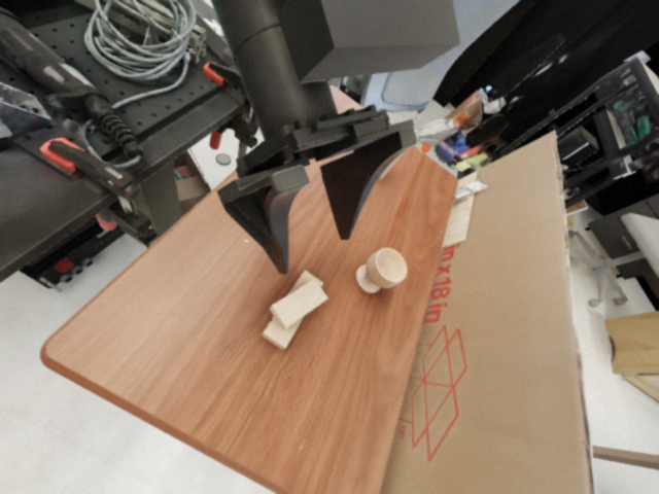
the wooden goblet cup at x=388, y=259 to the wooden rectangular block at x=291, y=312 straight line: 146 millimeters
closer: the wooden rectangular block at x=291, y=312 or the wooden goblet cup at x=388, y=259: the wooden rectangular block
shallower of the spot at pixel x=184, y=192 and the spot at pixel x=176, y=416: the spot at pixel x=176, y=416
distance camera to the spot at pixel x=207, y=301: 286 millimeters
